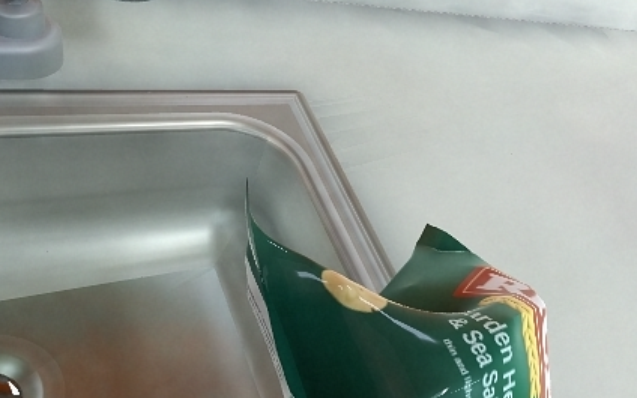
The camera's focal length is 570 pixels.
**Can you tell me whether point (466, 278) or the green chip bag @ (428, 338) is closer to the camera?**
the green chip bag @ (428, 338)

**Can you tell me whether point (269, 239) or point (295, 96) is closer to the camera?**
point (269, 239)

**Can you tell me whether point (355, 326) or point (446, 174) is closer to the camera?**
point (355, 326)

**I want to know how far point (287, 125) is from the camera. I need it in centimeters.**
44.1 centimetres

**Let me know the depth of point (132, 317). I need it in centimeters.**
42.7 centimetres

